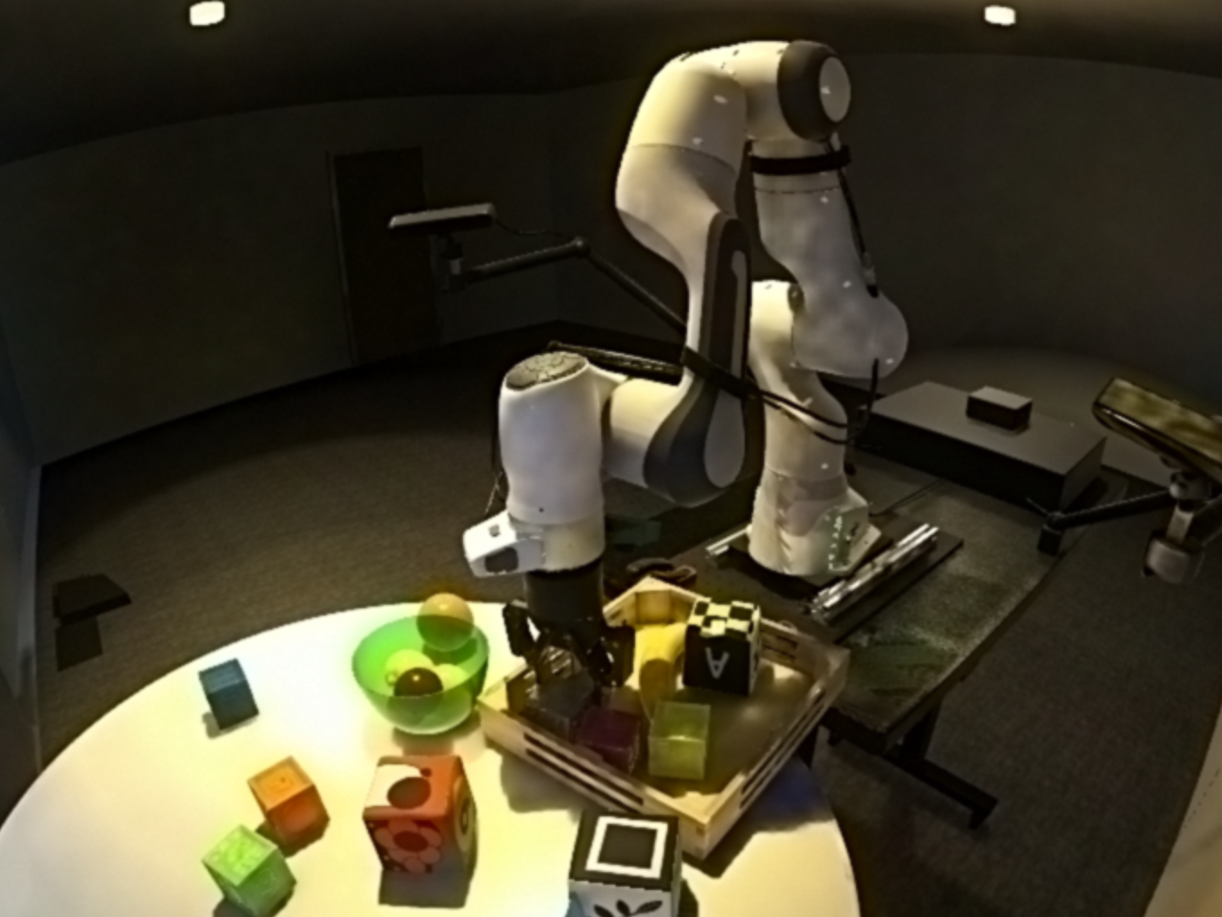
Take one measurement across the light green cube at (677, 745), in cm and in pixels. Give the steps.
Real size ≈ 7.3 cm
Edges: (675, 776), (681, 703)
Size in the image = √((681 - 675)² + (776 - 703)²) = 73 px
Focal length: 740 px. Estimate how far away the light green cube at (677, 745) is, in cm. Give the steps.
Distance from the camera = focal length · real size / size in the image = 740 · 7.3 / 73 = 74.0 cm
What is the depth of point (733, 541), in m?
1.131
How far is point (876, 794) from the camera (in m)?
1.992
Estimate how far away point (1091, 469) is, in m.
1.356
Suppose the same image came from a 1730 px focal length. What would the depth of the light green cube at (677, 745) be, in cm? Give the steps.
Distance from the camera = focal length · real size / size in the image = 1730 · 7.3 / 73 = 173.0 cm
